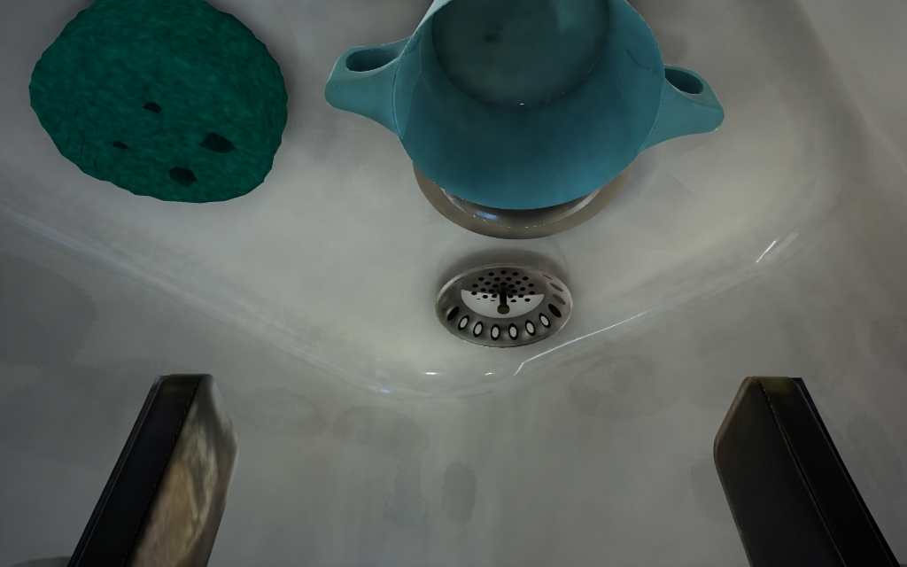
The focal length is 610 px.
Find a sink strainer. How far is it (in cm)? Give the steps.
Pixel: (525, 335)
Opposite edges: (435, 305), (573, 305)
Span in the image = 573 - 435 = 138 px
Physical span: about 8.8 cm
Depth = focal length * physical span / span in the image = 610 * 8.8 / 138 = 38.9 cm
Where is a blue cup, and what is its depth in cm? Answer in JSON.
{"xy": [504, 79], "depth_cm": 26.9}
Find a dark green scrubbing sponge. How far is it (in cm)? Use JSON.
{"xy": [201, 133], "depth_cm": 25.8}
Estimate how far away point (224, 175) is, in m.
0.28
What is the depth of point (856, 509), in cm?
7.3
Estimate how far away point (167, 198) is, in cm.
29.4
